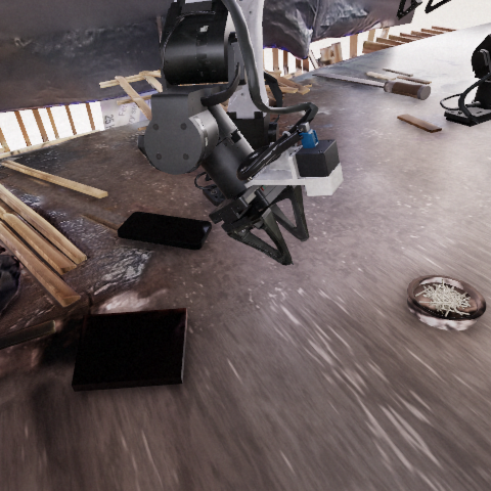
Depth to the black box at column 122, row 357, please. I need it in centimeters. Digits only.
45.3
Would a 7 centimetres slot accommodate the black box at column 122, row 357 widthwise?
no
